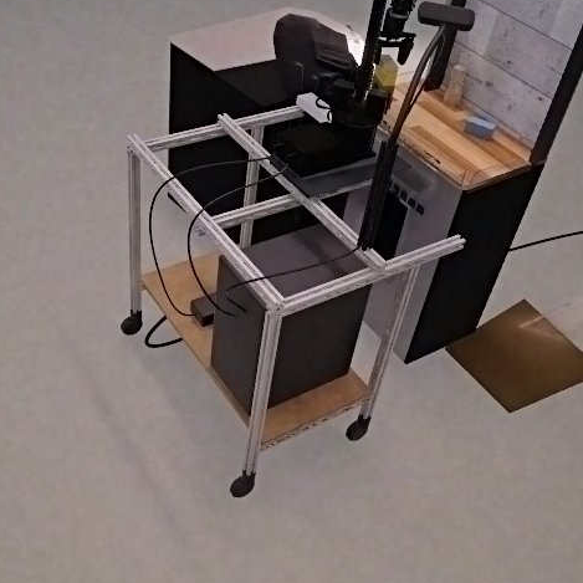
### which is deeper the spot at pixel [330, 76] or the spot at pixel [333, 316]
Farther: the spot at pixel [330, 76]

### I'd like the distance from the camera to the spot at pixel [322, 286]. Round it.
It's 1.3 metres away.

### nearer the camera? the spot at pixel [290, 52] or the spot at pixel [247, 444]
Looks like the spot at pixel [247, 444].

